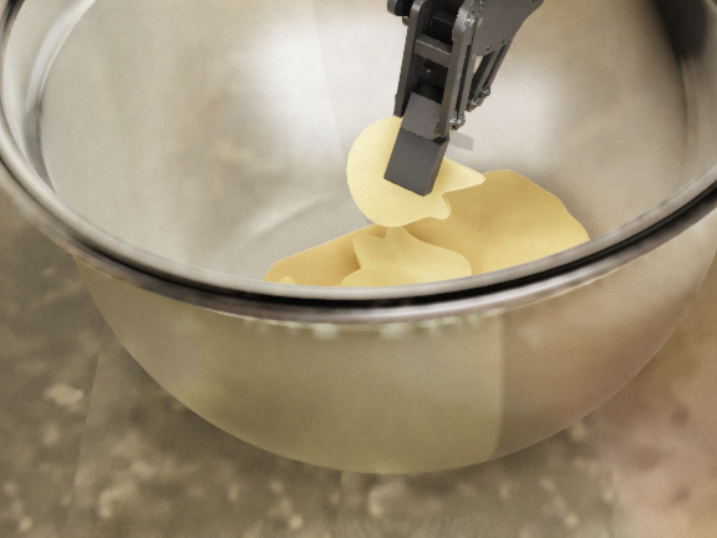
The camera is separated from pixel column 265, row 84 by 88.9 cm.
The camera is separated from pixel column 141, row 173 by 85.7 cm.
distance from pixel column 136, row 226 to pixel column 708, row 37 is roughly 20.3 cm
